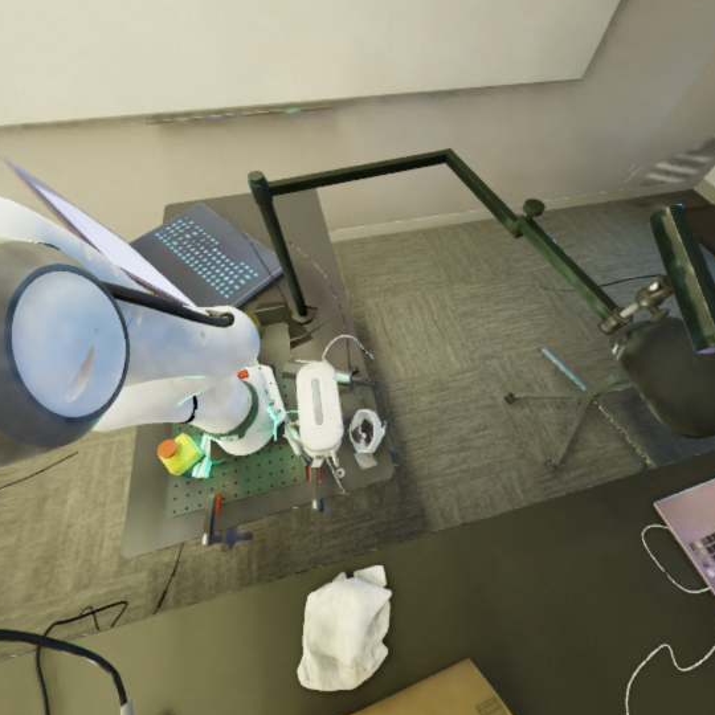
Question: Quick sanity check: the vr controller @ (362,434) more than 150 centimetres out from the camera?
A: No
B: Yes
Answer: A

Question: Give me the depth of the vr headset @ (325,428).
A: 58.0 centimetres
B: 117.4 centimetres
C: 82.5 centimetres
Answer: A

Question: Give the depth of the stop switch @ (182,460) relative to the camera.
A: 69.2 centimetres
B: 37.7 centimetres
Answer: A

Question: whats closer to the camera pixel (494,498) or pixel (224,483)
A: pixel (494,498)
B: pixel (224,483)
Answer: B

Question: Between the vr controller @ (362,434) and the white crumpled cloth @ (334,665), how far is it?
A: 50.4 centimetres
B: 32.4 centimetres
Answer: A

Question: How far off is pixel (184,277) from whoever took this picture?
A: 23.5 centimetres
B: 100.2 centimetres
C: 48.5 centimetres
Answer: B

